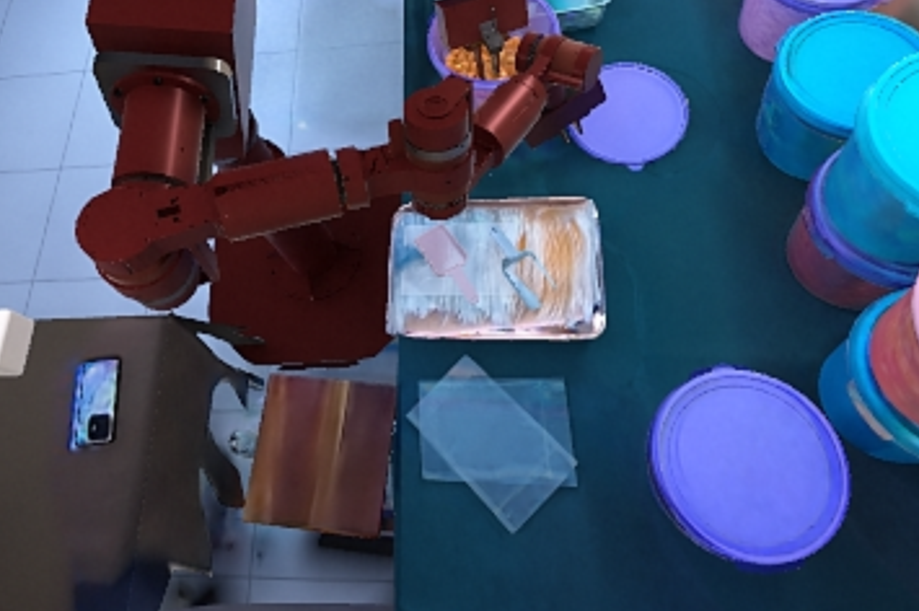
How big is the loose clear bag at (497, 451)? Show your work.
True size ≈ 22.3 cm
Opposite edges: (434, 388), (546, 499)
Size in pixels = √((546 − 434)² + (499 − 388)²) = 158 px
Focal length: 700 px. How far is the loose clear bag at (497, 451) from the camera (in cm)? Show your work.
Depth = focal length × true size ÷ size in pixels = 700 × 22.3 ÷ 158 = 98.8 cm
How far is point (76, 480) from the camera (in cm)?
128.4
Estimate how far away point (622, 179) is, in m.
1.188
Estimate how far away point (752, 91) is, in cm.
121.7
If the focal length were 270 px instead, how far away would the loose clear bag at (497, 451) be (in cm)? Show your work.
Depth = focal length × true size ÷ size in pixels = 270 × 22.3 ÷ 158 = 38.1 cm
